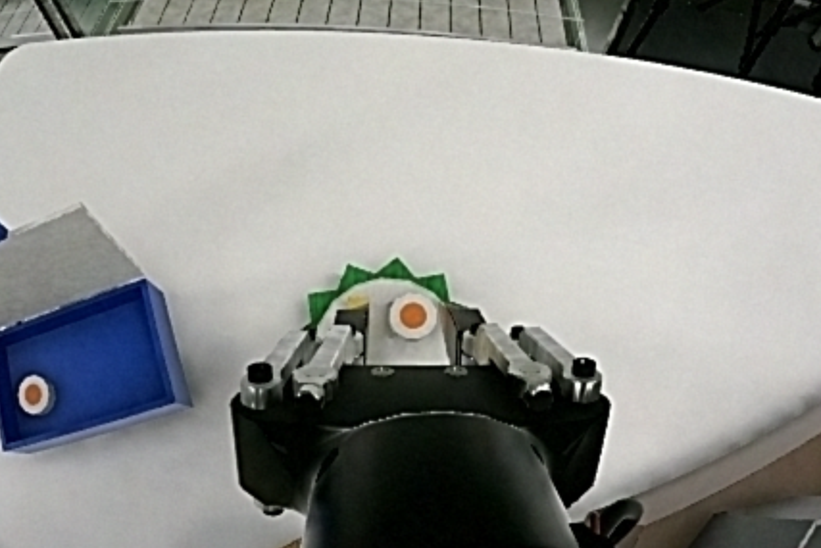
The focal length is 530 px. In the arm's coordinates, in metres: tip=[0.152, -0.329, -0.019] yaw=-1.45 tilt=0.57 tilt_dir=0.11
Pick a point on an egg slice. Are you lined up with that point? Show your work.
Egg slice: at (418, 308)
Going straight down, the gripper lands at: (401, 324)
Error right in the image ≈ 0.009 m
Error up in the image ≈ 0.008 m
Image right, in the arm's axes = (cos(yaw), sin(yaw)) = (cos(-1.45), sin(-1.45)) = (0.121, -0.993)
Image up, in the arm's axes = (-sin(yaw), cos(yaw)) = (0.993, 0.121)
Move = error right * image right + error up * image up = 0.009 * (0.121, -0.993) + 0.008 * (0.993, 0.121) = (0.009, -0.008) m
Target = tip + move = (0.152, -0.329) + (0.009, -0.008) = (0.161, -0.337) m
Distance to move = sqrt(0.009^2 + (-0.008)^2) = 0.012 m
Lined up (within 0.02 m)? 0.012 < 0.02, so yes
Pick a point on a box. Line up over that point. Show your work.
Box: at (118, 387)
Going straight down, the gripper lands at: (401, 324)
Error right in the image ≈ -0.165 m
Error up in the image ≈ -0.037 m
Image right, in the arm's axes = (cos(yaw), sin(yaw)) = (cos(-1.45), sin(-1.45)) = (0.121, -0.993)
Image up, in the arm's axes = (-sin(yaw), cos(yaw)) = (0.993, 0.121)
Move = error right * image right + error up * image up = -0.165 * (0.121, -0.993) + (-0.037) * (0.993, 0.121) = (-0.057, 0.159) m
Target = tip + move = (0.152, -0.329) + (-0.057, 0.159) = (0.095, -0.170) m
Distance to move = sqrt((-0.057)^2 + 0.159^2) = 0.169 m
Lined up before moving (within 0.02 m)? 0.169 >= 0.02, so no
